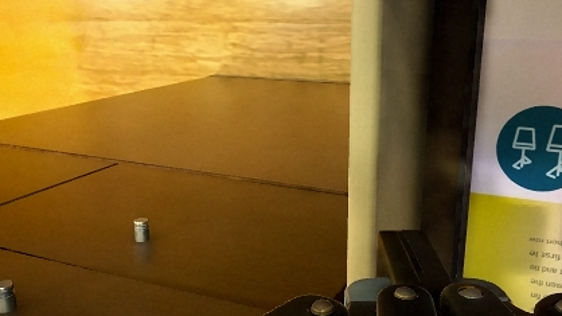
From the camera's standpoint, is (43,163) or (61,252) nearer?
(61,252)

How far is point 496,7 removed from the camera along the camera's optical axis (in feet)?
0.745

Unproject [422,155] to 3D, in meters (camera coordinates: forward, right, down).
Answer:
(0.261, 0.064, -0.001)

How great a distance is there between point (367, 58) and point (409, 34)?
34 millimetres

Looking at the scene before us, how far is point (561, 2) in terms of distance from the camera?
0.216 m

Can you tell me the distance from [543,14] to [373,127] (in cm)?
8.3

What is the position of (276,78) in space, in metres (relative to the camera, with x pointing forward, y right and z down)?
(1.372, -0.010, -0.184)

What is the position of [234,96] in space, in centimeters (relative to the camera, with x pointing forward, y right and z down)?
(113.5, -8.9, -11.8)

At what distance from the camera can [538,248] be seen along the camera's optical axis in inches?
9.45

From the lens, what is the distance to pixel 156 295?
36.5cm

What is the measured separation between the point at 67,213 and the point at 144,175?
120 mm

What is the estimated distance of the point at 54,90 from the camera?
68.47 inches

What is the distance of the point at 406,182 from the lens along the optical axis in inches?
9.50

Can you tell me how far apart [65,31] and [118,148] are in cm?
105.8

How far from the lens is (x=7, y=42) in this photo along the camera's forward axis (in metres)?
1.780

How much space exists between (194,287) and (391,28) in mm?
244

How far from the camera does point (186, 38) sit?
4.855ft

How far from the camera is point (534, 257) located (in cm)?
24.2

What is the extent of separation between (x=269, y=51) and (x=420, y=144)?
1154 mm
